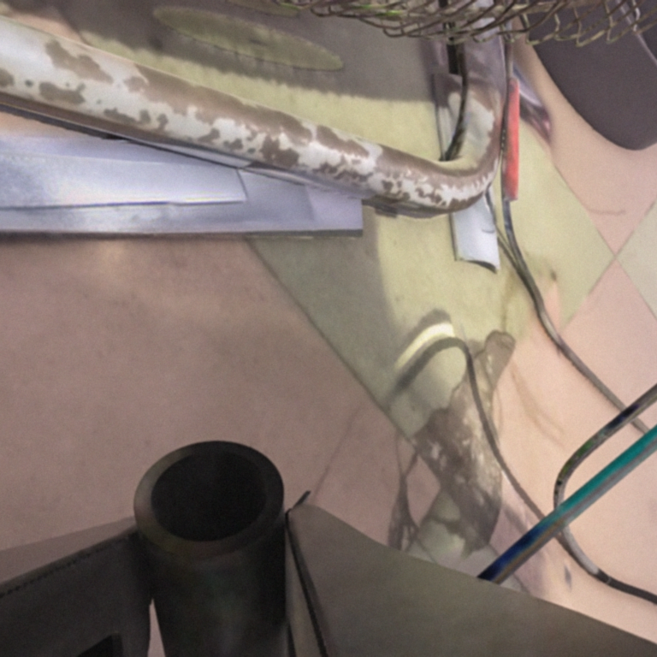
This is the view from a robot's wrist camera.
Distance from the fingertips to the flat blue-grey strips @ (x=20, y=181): 0.204 metres.
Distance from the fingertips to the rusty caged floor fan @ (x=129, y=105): 0.220 metres.
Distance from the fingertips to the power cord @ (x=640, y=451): 0.162 metres.
